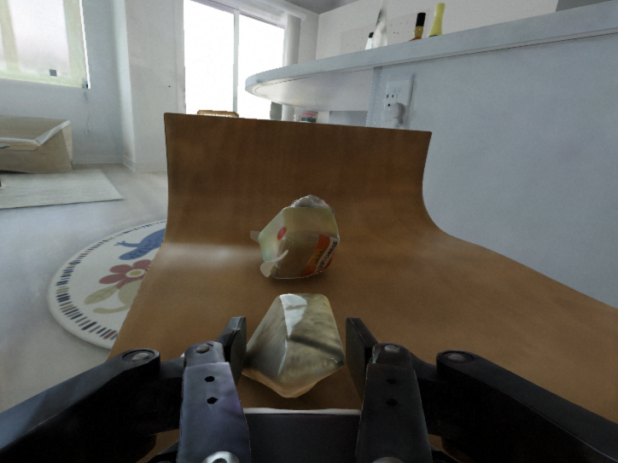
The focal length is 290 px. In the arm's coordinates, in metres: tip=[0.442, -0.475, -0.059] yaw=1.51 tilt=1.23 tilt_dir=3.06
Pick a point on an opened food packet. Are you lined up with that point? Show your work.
Opened food packet: at (306, 253)
Spot straight below the gripper: (292, 368)
Gap right in the image ≈ 0.010 m
Gap up in the image ≈ 0.081 m
Image right, in the arm's axes = (cos(yaw), sin(yaw)) = (cos(1.51), sin(1.51)) = (0.061, 0.998)
Image up, in the arm's axes = (-sin(yaw), cos(yaw)) = (-0.998, 0.061)
Move = gap right · image right + gap up · image up = 0.010 · (0.061, 0.998) + 0.081 · (-0.998, 0.061) = (-0.080, 0.015) m
Goal = tip + move = (0.442, -0.475) + (-0.080, 0.015) = (0.362, -0.460) m
Length of the move = √((-0.080)² + 0.015²) = 0.081 m
Lined up (within 0.02 m)? 0.081 ≥ 0.02, so no
